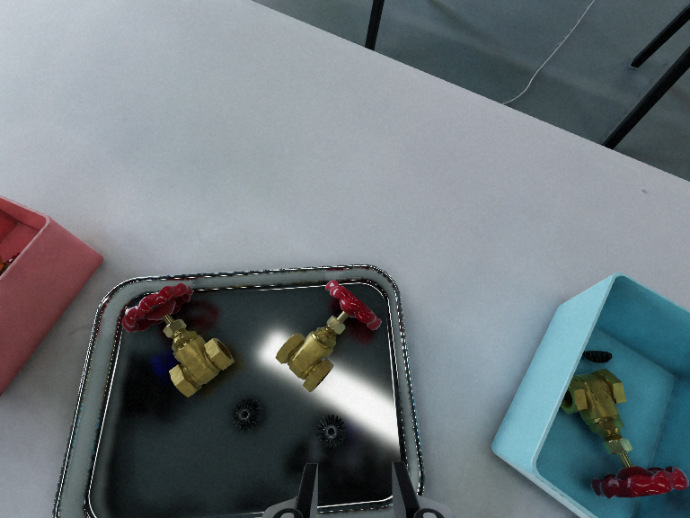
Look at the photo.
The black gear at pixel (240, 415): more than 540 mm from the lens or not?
Nope
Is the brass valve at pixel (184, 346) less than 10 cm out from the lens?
Nope
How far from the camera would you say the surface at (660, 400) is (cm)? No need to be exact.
Roughly 24 cm
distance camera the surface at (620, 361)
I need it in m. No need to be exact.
Roughly 0.26 m
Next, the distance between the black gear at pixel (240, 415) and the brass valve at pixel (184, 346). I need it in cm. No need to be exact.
Roughly 6 cm
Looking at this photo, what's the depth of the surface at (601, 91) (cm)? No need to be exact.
Roughly 141 cm
